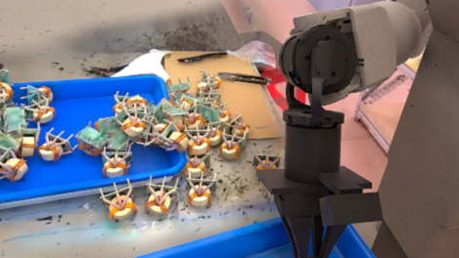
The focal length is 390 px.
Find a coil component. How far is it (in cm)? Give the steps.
Position in the image: (195, 142)
Endpoints: (197, 125), (199, 154)
Apparent span = sqrt((199 - 197)**2 + (154 - 125)**2) = 29 px
Physical span ~ 4.2 cm
Depth = focal length * physical span / apparent span = 390 * 4.2 / 29 = 56.5 cm
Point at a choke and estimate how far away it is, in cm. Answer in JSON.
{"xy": [14, 168], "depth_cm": 46.5}
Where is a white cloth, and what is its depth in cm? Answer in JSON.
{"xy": [137, 65], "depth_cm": 72.4}
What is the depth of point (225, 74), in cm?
76.3
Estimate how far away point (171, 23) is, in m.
0.959
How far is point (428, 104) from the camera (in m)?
0.641
